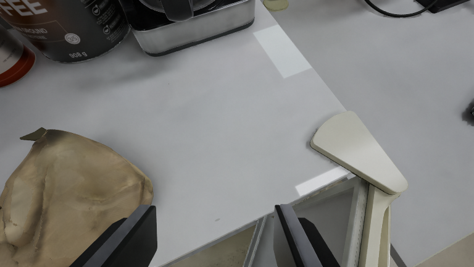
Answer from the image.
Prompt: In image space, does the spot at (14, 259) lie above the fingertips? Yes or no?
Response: No.

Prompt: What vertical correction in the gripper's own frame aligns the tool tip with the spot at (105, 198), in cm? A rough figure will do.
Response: Move the gripper 3 cm down.

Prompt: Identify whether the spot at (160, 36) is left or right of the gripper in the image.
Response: I'd say left.

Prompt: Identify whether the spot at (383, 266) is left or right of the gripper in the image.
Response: I'd say right.

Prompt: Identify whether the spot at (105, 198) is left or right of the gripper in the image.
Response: I'd say left.

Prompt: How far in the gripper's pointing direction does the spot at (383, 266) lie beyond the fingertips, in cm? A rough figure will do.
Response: Approximately 12 cm.

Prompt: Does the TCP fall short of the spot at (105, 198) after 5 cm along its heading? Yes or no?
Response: yes

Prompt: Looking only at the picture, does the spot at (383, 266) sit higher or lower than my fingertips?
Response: The spot at (383, 266) is lower in the picture.

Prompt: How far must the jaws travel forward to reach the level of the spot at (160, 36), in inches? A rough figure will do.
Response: Looks like 9 in.

